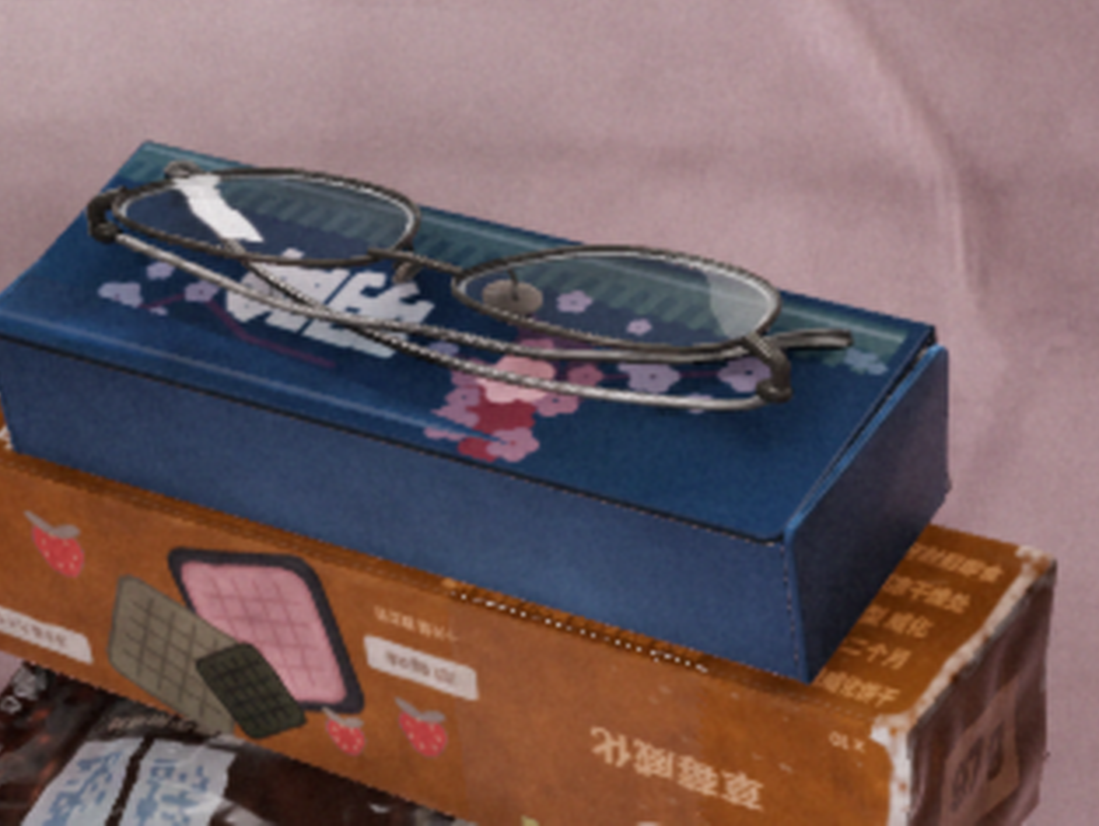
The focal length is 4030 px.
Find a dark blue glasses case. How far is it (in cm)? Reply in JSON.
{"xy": [775, 575], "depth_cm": 63.9}
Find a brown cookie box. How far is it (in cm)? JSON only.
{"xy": [334, 631], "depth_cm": 70.0}
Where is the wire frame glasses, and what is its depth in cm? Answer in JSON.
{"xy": [729, 313], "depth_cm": 65.5}
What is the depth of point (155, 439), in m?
0.70
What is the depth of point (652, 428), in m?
0.66
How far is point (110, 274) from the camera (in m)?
0.71
